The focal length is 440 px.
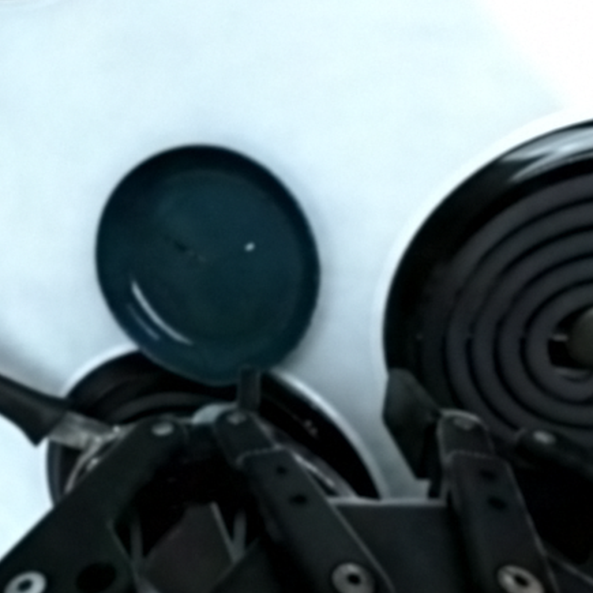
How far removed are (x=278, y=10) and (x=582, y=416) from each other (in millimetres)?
234

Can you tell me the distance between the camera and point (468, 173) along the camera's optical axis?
211 mm

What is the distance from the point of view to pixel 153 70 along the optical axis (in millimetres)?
229

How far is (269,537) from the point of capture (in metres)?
0.079

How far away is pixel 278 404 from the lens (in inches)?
9.98

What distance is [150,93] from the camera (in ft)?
0.761

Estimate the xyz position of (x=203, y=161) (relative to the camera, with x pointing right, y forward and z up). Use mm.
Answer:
(-50, 224, 67)

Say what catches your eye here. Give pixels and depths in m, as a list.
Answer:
- dark teal dish [177,269]: 0.248 m

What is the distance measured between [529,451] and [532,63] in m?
0.163

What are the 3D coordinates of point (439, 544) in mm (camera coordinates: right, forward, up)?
(25, 82, -46)

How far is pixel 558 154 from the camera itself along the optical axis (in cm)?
20.1

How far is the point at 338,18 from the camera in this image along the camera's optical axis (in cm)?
20.8

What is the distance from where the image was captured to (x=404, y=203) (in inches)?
8.69
